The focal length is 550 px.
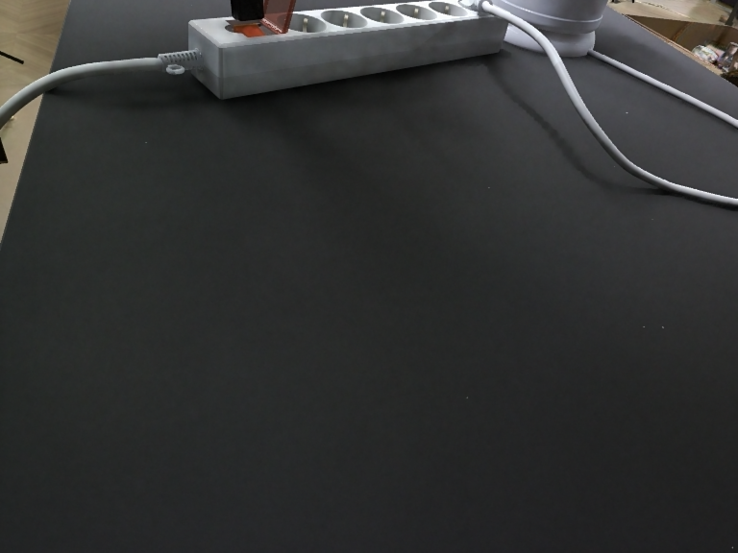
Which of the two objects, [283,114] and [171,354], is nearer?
[171,354]

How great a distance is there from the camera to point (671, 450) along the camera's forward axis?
24.1 centimetres

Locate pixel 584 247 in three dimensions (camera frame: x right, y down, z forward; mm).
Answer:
(135, -18, 345)

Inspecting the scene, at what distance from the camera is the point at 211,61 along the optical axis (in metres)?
0.390

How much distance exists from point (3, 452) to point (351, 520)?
0.405 ft

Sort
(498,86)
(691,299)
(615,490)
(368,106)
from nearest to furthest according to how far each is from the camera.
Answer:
(615,490) → (691,299) → (368,106) → (498,86)

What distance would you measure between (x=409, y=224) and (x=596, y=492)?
175mm

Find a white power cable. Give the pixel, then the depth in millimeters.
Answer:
[60, 77], 367 millimeters

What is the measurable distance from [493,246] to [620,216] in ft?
0.370

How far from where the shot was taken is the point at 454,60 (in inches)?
21.36

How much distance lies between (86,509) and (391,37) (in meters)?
0.417

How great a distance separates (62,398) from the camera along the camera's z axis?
0.211 metres

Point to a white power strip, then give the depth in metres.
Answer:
(269,48), 0.401 metres

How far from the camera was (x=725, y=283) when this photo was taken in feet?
1.121

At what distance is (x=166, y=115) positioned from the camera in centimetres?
37.5

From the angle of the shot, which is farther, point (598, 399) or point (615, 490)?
point (598, 399)

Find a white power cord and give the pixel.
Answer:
(619, 160)

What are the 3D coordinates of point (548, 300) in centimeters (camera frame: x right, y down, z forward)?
(9.8, 1.3, 30.2)

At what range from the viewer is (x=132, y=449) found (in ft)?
0.658

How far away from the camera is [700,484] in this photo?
0.231m
